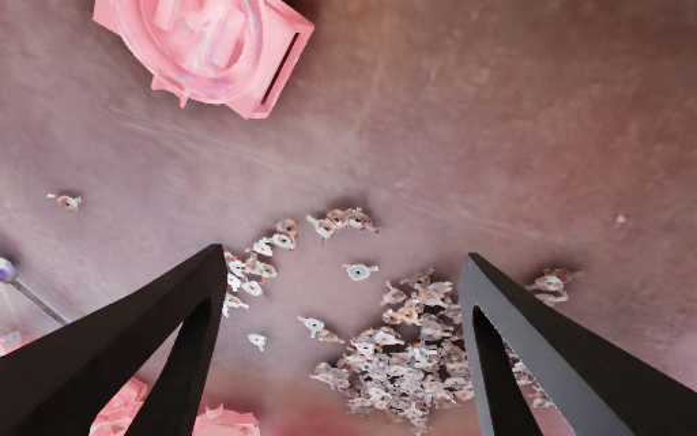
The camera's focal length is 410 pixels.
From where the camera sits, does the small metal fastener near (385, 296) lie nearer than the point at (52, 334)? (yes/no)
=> no
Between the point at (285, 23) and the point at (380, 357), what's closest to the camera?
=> the point at (285, 23)
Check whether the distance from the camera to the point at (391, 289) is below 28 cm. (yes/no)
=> yes
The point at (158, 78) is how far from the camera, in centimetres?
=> around 12.7 cm
